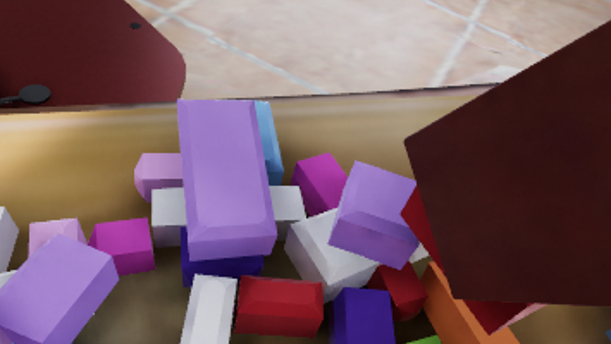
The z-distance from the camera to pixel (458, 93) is 19 centimeters.
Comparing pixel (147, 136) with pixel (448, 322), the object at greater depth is pixel (147, 136).
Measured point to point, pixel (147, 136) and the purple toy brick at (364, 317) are 7 centimeters apart.
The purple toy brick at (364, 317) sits 8 centimeters from the camera.
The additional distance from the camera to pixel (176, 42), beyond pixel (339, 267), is 90 centimeters.
